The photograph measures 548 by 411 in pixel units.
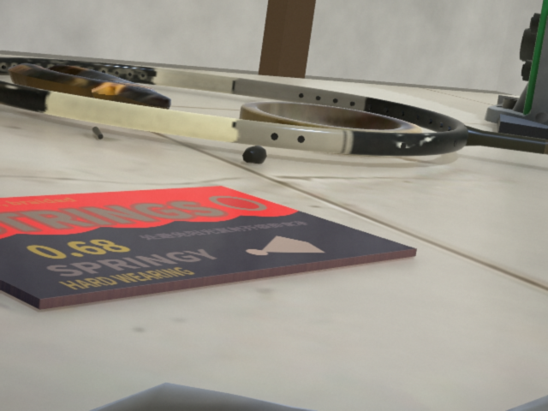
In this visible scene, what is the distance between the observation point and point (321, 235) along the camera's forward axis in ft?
1.066

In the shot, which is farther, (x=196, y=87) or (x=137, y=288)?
(x=196, y=87)

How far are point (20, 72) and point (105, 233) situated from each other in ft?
0.946

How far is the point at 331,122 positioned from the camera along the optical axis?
580 millimetres

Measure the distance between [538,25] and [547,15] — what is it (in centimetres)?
3.3

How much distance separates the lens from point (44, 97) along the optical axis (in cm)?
48.0

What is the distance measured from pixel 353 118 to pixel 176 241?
0.296m

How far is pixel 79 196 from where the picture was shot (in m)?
0.331

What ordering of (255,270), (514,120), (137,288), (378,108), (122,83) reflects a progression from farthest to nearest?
(514,120) → (378,108) → (122,83) → (255,270) → (137,288)

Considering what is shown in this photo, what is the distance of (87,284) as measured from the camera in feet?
0.805

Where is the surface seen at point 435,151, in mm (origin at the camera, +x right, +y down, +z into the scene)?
(71, -24, 501)

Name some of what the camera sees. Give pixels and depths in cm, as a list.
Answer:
- small black cylinder [258, 154]: 44.3 cm

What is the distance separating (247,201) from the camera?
0.358 metres

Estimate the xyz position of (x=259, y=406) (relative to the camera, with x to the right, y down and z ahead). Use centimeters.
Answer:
(-0.1, 1.6, 9.4)

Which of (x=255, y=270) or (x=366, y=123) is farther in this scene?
(x=366, y=123)

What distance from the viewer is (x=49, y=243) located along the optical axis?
275 mm

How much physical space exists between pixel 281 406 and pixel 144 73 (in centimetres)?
57.3

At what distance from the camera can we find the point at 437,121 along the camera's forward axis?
0.592m
